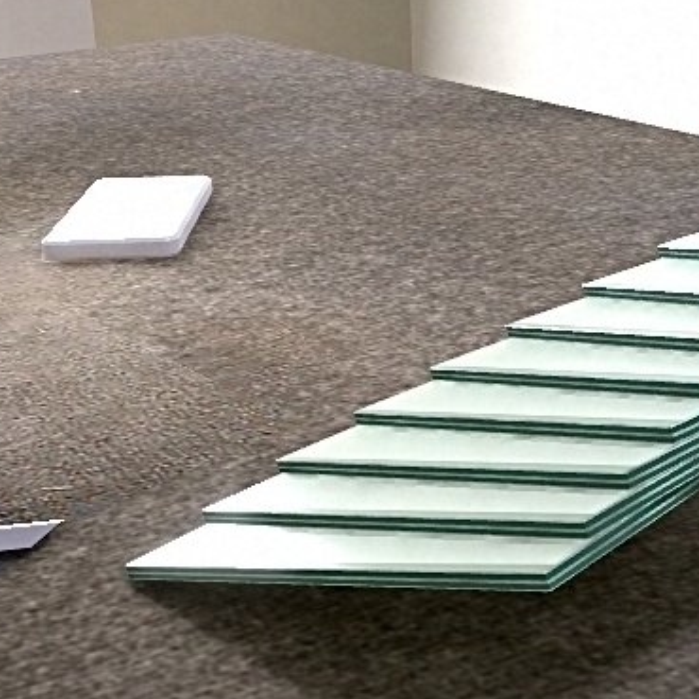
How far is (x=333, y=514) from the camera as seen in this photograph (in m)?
0.38

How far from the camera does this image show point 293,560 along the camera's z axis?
367mm

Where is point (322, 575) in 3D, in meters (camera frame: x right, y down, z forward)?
(-0.007, 0.056, 0.352)

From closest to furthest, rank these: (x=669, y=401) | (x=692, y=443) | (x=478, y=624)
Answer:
(x=692, y=443)
(x=669, y=401)
(x=478, y=624)

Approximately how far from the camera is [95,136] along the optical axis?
3.553 ft

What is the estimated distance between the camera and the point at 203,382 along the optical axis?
57.4 cm

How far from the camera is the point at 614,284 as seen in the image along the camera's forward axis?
48.5cm

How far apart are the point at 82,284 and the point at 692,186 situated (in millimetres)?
371

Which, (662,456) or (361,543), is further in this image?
(361,543)

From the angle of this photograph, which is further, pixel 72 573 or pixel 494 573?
pixel 72 573

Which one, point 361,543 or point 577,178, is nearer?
point 361,543

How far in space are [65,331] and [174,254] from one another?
12.3 centimetres

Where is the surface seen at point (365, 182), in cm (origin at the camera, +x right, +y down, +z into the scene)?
(1.0, -10.5, 89.8)

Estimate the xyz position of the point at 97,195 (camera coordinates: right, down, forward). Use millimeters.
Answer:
(-150, -91, 846)

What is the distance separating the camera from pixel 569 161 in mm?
928

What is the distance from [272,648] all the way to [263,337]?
0.853ft

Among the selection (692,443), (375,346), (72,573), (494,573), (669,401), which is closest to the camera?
(494,573)

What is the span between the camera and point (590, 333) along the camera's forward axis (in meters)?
0.44

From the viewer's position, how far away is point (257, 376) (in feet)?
1.89

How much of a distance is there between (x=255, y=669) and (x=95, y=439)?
0.576 feet

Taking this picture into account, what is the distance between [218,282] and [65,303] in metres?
0.08

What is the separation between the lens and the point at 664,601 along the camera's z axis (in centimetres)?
39.4

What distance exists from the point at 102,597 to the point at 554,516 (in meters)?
0.15
